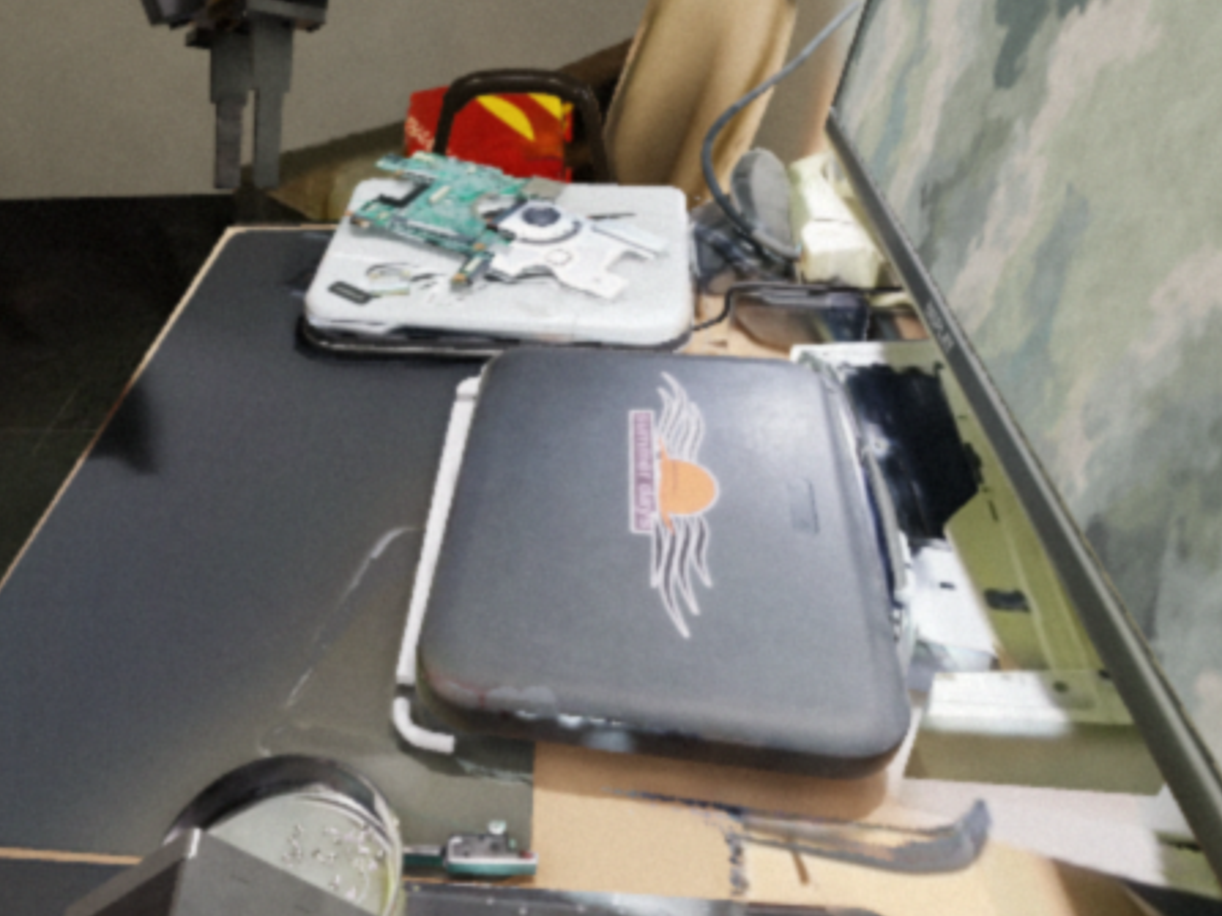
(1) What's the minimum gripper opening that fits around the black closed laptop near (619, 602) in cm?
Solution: Approximately 21.1 cm.
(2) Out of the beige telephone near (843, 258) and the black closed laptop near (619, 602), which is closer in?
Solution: The black closed laptop.
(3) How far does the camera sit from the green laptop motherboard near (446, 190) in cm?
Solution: Approximately 76.3 cm.
